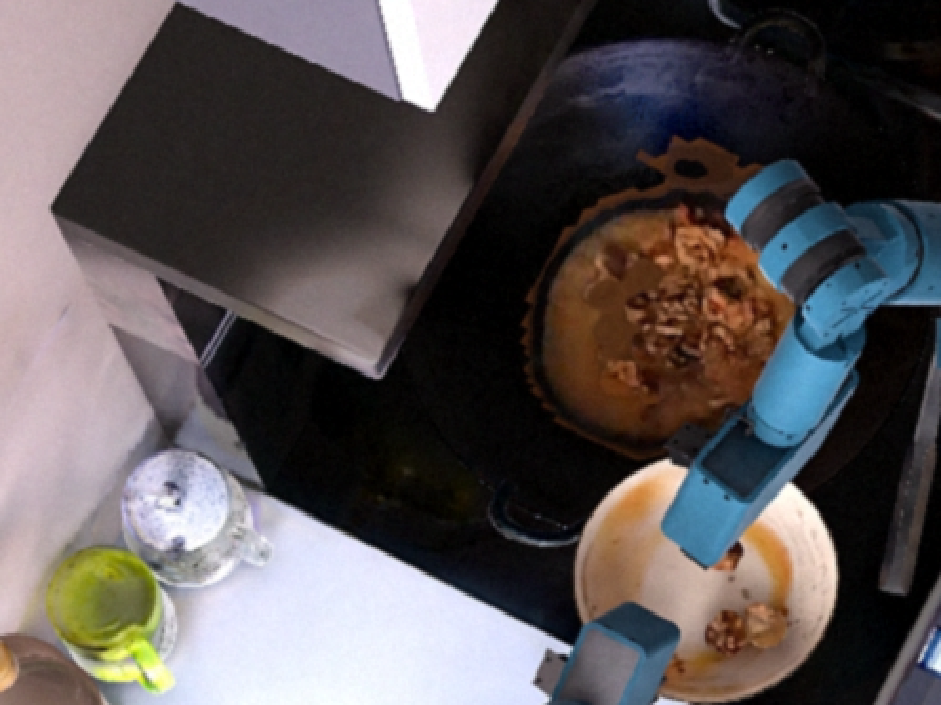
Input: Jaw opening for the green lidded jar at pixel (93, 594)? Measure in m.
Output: 0.08 m
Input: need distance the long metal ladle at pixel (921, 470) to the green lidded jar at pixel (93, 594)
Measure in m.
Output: 0.64 m
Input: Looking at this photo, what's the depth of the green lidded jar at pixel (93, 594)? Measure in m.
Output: 2.42 m
